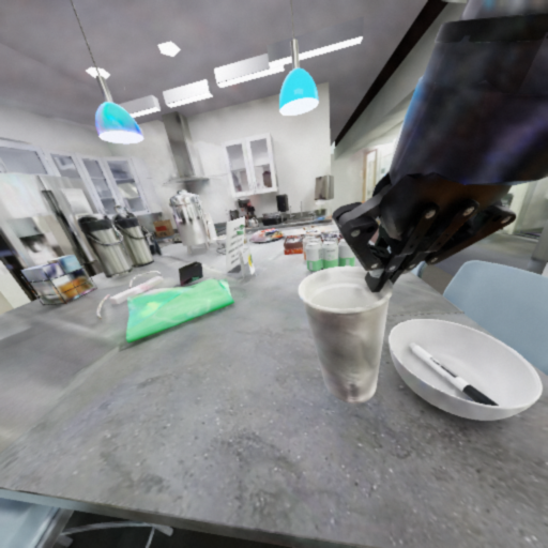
Between the airpot at pixel <138, 242> and the steel coffee urn at pixel <183, 209>, what's the distance, in inches? Roughly is fine. Answer: It comes to 15 inches.
Work out which of the airpot at pixel <138, 242> and the cup at pixel <354, 374> is closer to the camera. Answer: the cup
What's the depth to the steel coffee urn at pixel <183, 209>, in inches? Roughly is fine. Answer: It's 53 inches away.
How far does the white rectangular stick at pixel <128, 292> lie from the point of view of this shot, in inches? Roughly is fine. Answer: Roughly 33 inches.
Estimate how far from the lens the green folded cloth at pixel <180, 300> is. Report lengths in inches. Roughly is fine. Answer: 27 inches, roughly.
Next: the spot at <367, 428> or the spot at <155, 413>, which is closer to the camera? Answer: The spot at <367, 428> is closest.
Tell me how far into the scene the white bowl at pixel <498, 379> sits, measured from the camera. Report lengths in inches. Roughly is fine. Answer: The camera is 12 inches from the white bowl at pixel <498, 379>.
Along the viewing direction, how far away is the spot at <380, 187>, in inches? Roughly is fine. Answer: Estimated at 5 inches.
